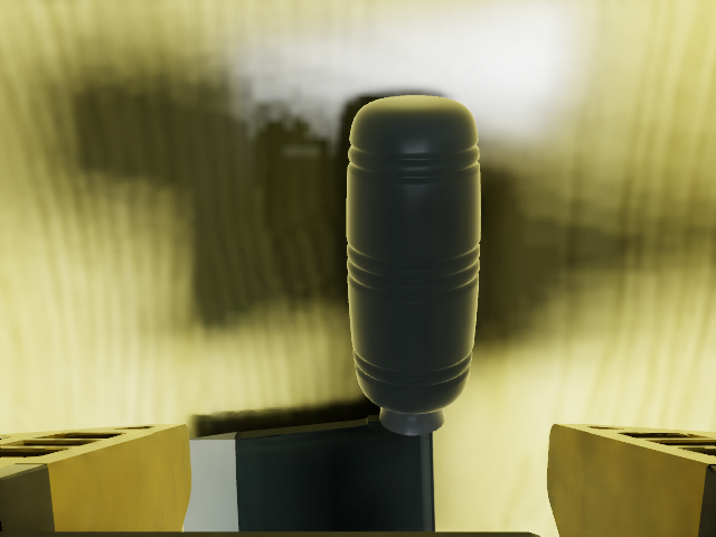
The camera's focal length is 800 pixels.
how far between the surface at (85, 113) and the surface at (0, 85)
(Unit: centimetres)
I get 2.3 centimeters.
What's the straight distance from the surface at (467, 421) over to the surface at (37, 402) (centimetres)?
It comes to 12.9 centimeters.
Please give distance of the surface at (404, 492) from the surface at (638, 336). (Unit: centimetres)
8.1 centimeters or so.
depth from camera for the surface at (638, 336)
(Unit: centimetres)
About 22.9 centimeters.
In this picture, how far from the camera is the surface at (109, 207) (centimetres)?
Looks like 22.0 centimeters.
